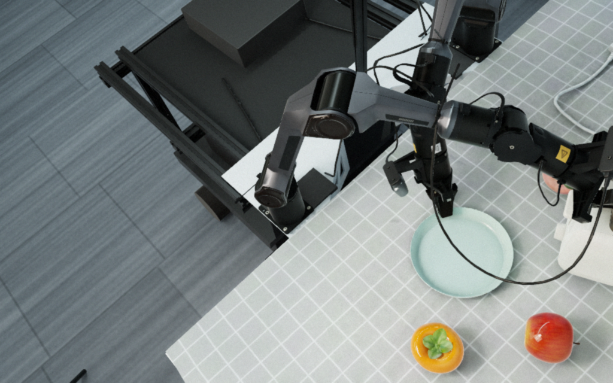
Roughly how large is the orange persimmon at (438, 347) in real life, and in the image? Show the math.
Actual size ≈ 8.6 cm
Edges: (410, 347), (463, 347)
Size in the image = 463 - 410 = 53 px
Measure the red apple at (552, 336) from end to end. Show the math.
Actual size ≈ 7.9 cm
Edges: (552, 312), (552, 363)
Size in the image = 363 - 312 = 51 px
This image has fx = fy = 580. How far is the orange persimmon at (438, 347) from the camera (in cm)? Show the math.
Depth = focal length × actual size / size in the image = 580 × 8.6 / 53 = 94.1 cm
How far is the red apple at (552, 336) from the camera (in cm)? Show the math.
Depth = focal length × actual size / size in the image = 580 × 7.9 / 51 = 89.8 cm
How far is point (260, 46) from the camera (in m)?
1.494
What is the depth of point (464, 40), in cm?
131.2
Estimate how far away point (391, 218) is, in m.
1.148
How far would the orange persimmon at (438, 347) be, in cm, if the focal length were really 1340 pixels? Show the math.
Depth = focal length × actual size / size in the image = 1340 × 8.6 / 53 = 217.4 cm
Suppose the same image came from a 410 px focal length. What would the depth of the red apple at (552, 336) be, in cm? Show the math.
Depth = focal length × actual size / size in the image = 410 × 7.9 / 51 = 63.5 cm
